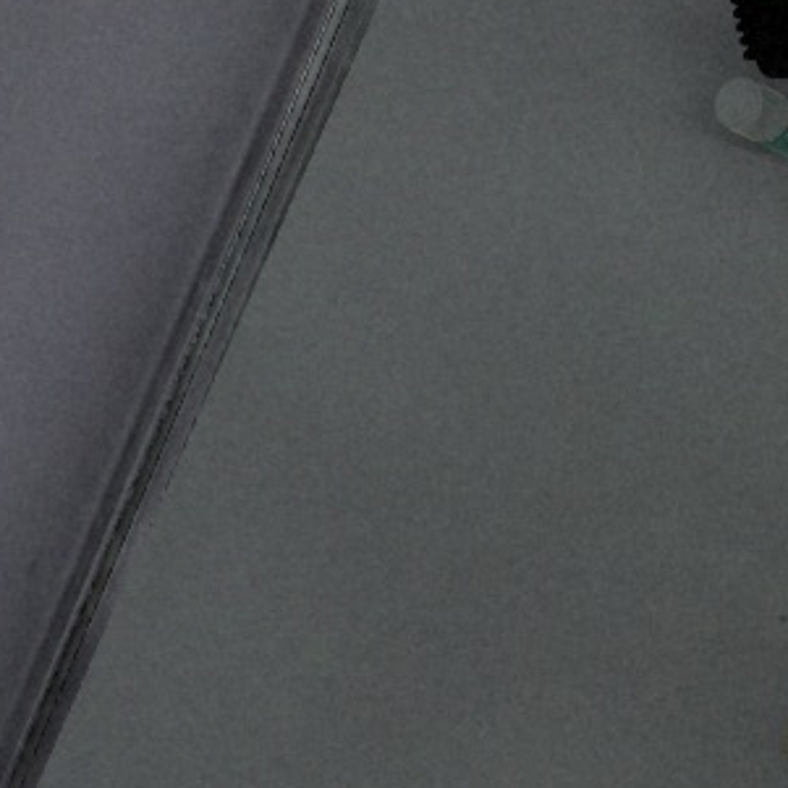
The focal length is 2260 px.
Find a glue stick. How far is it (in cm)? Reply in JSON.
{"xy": [755, 108], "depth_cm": 79.9}
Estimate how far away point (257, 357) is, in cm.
102.4
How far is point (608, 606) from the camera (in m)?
0.88
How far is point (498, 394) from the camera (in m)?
0.94
